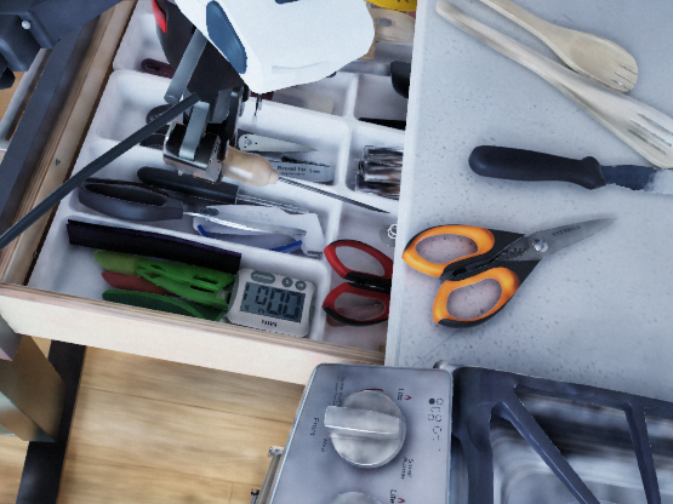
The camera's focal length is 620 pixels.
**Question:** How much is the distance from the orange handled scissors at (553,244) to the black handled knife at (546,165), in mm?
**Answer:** It comes to 77 millimeters.

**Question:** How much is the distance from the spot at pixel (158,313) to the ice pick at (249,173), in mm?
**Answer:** It comes to 162 millimeters.

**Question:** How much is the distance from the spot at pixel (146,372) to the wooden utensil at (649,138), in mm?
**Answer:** It comes to 1070 millimeters.

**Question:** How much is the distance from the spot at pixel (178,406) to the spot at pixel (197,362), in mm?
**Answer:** It comes to 747 millimeters.

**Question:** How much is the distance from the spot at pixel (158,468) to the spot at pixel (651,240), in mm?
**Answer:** It comes to 1034 millimeters.

